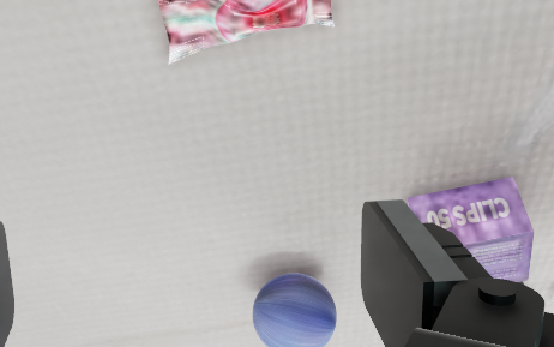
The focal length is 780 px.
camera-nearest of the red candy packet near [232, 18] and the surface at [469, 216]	red candy packet near [232, 18]
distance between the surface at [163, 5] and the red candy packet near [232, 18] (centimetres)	3.4
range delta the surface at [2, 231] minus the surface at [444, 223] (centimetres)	-39.0
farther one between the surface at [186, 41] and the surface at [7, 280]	surface at [186, 41]
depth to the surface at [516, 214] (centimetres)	52.8
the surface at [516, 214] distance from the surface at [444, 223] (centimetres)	4.5
